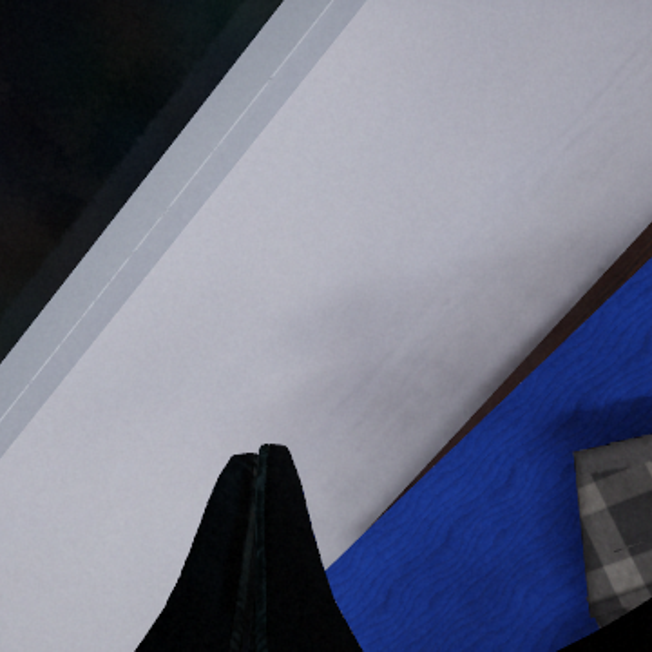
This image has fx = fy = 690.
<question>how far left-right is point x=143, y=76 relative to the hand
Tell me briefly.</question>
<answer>Close to 8.7 centimetres to the left.</answer>
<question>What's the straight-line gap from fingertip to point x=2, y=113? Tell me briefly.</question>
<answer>I estimate 38.8 centimetres.</answer>
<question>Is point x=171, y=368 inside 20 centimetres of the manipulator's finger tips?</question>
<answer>Nope</answer>
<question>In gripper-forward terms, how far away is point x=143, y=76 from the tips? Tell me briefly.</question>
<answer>37.5 centimetres.</answer>
